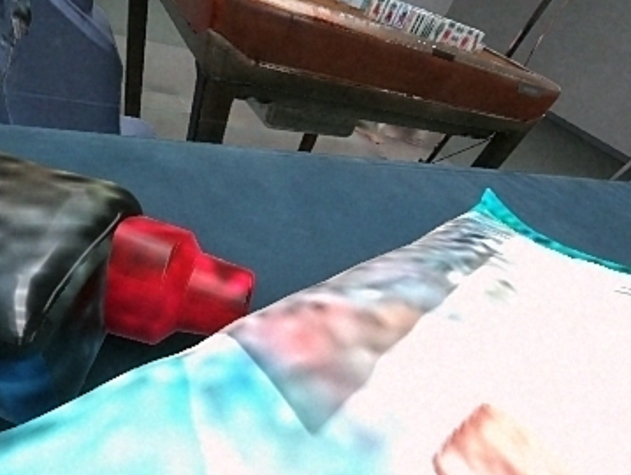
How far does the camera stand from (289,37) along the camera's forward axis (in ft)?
2.145

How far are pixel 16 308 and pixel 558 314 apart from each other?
0.113 meters

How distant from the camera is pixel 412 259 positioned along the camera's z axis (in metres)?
0.097

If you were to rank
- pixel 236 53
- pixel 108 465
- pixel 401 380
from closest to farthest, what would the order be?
pixel 108 465 < pixel 401 380 < pixel 236 53

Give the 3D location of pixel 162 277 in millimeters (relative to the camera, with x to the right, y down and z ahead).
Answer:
(-32, 8, 69)

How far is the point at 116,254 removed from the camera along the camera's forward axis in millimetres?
67

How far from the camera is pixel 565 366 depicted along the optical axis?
0.073m

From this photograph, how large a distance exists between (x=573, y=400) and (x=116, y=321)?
0.082m

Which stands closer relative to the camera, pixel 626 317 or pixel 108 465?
pixel 108 465

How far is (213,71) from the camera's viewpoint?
0.628m

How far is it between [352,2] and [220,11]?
0.485 meters

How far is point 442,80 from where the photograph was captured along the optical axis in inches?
35.01

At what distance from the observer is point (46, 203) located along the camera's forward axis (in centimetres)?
6.4

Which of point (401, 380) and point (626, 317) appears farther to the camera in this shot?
point (626, 317)

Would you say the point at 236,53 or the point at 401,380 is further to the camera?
the point at 236,53

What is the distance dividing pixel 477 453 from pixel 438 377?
0.013 meters

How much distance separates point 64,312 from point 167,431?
28 millimetres

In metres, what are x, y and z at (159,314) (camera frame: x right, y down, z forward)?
(-0.033, 0.016, 0.069)

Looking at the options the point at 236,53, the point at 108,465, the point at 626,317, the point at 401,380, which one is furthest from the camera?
the point at 236,53

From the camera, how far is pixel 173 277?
0.071 m

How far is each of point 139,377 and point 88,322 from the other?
0.021 m

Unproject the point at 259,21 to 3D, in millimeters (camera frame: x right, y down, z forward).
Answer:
(-102, -337, 613)

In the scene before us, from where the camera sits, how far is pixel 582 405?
61 millimetres
